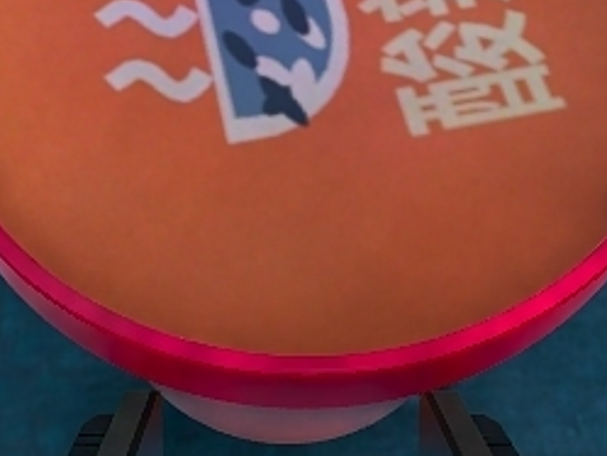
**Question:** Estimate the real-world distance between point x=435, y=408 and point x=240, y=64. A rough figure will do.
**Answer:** 8 centimetres

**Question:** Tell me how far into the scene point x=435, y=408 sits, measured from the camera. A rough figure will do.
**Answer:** 19 centimetres

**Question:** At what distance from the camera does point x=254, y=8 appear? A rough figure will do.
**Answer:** 15 centimetres

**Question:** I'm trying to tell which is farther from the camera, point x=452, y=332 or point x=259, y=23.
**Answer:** Point x=259, y=23

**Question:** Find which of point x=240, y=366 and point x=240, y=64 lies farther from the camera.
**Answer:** Point x=240, y=64

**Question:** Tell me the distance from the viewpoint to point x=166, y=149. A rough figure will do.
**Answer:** 14 centimetres

